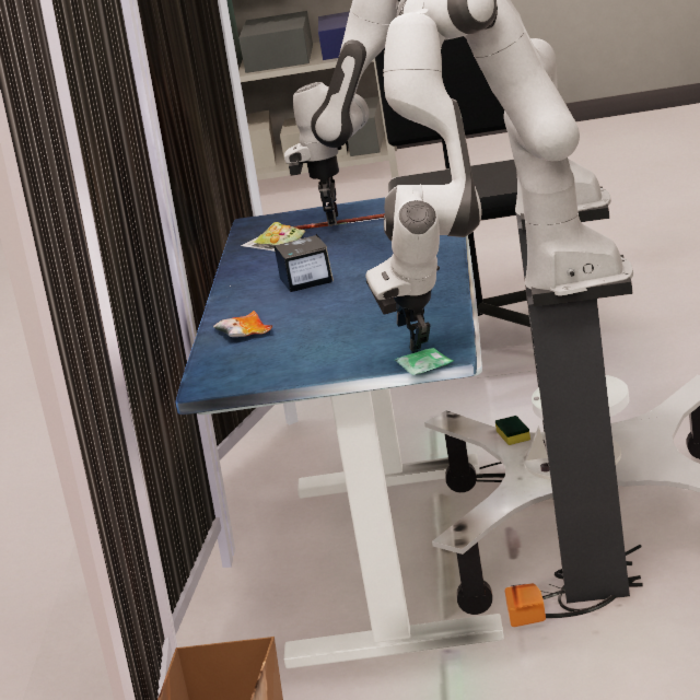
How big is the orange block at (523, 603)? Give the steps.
Physical size ≈ 8.0 cm
Endpoints: (507, 607), (543, 600)
Size in pixels = √((543 − 507)² + (607 − 600)²) = 37 px
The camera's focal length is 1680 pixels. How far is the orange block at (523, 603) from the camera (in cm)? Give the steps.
Distance from the camera = focal length × physical size / size in pixels = 1680 × 8.0 / 37 = 363.2 cm
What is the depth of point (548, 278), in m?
3.440
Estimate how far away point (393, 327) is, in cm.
346.0
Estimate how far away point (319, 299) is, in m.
3.688
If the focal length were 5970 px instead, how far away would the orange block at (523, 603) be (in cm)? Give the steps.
Distance from the camera = focal length × physical size / size in pixels = 5970 × 8.0 / 37 = 1290.8 cm
